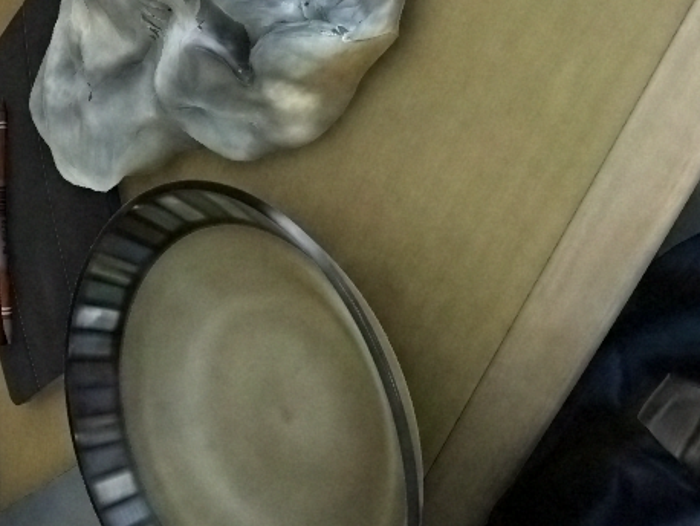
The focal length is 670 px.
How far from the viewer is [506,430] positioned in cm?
23.6

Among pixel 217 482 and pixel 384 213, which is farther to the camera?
pixel 217 482

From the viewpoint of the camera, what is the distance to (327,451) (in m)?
0.272

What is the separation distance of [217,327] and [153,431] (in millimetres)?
64

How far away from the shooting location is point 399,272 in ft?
0.840

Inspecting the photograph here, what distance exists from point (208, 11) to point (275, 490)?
203 millimetres

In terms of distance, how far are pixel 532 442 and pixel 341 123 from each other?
0.146 meters

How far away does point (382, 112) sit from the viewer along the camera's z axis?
0.257 meters

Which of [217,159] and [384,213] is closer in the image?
[384,213]

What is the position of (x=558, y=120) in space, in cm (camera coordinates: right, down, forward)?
(6.8, -4.9, 21.5)

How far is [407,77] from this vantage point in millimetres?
250

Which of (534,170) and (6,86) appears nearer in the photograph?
(534,170)

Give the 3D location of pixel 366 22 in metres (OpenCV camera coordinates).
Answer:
(0.003, -0.084, 0.228)

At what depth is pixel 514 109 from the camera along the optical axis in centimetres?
22.5

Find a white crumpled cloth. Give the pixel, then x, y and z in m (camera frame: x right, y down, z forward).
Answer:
(222, 54), at (-0.050, -0.078, 0.245)

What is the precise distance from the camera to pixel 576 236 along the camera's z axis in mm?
213

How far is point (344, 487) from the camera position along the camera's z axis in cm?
26.7

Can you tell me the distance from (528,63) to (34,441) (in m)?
0.433
